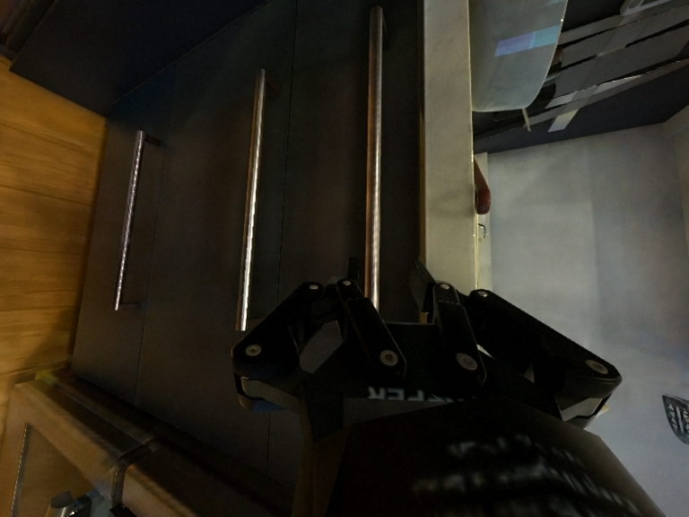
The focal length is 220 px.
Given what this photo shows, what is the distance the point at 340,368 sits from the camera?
78 millimetres

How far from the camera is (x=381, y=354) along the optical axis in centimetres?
7.4

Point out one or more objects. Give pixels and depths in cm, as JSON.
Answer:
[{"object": "drawer", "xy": [226, 170], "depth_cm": 34.5}]

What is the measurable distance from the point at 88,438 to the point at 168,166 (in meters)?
0.446

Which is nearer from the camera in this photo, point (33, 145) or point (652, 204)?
point (33, 145)

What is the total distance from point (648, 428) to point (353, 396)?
0.957 metres

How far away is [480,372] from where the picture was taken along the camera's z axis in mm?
70

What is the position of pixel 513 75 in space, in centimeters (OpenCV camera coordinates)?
(16.7, -18.0, 21.8)

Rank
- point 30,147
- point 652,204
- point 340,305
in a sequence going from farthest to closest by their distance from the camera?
point 652,204 > point 30,147 > point 340,305

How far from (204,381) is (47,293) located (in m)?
0.584

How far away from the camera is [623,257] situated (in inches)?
23.30

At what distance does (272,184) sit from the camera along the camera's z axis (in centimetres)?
30.1

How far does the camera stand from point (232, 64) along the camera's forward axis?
369 millimetres

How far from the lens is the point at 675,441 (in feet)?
1.710

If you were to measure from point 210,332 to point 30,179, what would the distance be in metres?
0.654

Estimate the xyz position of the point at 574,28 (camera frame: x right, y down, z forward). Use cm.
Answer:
(39.5, -39.5, 37.9)

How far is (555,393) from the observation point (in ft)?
0.255

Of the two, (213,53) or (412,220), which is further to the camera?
(213,53)
